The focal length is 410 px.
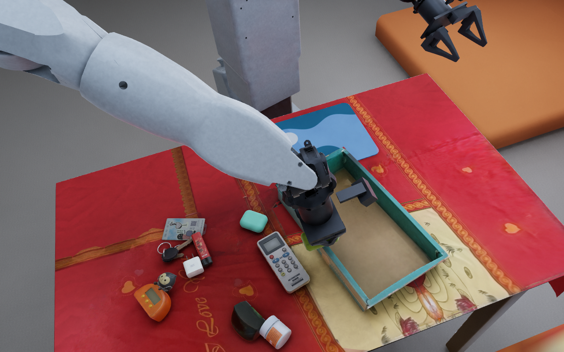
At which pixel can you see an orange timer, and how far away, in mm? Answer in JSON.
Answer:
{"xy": [148, 294], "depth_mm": 796}

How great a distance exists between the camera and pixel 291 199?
25.45 inches

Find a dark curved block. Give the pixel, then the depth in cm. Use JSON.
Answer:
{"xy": [243, 324], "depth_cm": 74.7}

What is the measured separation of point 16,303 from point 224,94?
1.187 meters

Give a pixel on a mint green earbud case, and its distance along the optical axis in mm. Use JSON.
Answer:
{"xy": [246, 222], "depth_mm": 896}

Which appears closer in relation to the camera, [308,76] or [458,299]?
[458,299]

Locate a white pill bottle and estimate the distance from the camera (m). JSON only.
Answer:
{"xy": [277, 329], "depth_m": 0.732}

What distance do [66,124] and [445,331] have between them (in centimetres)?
211.1

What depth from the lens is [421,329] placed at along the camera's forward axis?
75.3 centimetres

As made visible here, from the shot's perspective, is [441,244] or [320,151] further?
[320,151]

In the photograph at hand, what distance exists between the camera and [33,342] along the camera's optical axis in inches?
60.71

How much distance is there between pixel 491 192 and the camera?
0.918m

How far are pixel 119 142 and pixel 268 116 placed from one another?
3.976 ft

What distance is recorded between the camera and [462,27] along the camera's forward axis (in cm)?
95.6

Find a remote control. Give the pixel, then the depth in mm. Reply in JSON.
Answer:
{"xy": [275, 245], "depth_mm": 865}

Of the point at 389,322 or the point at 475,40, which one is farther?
the point at 475,40

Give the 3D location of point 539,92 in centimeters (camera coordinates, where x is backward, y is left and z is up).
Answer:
(-191.2, -119.7, 38.9)

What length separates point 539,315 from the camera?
4.781ft

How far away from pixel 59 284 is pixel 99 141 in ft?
4.737

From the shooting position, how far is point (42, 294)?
165.7 centimetres

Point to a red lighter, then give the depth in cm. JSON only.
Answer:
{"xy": [195, 237], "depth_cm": 89.2}

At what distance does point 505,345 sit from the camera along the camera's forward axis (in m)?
1.406

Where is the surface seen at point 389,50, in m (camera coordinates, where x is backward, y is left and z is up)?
(-2.363, -0.617, 0.724)
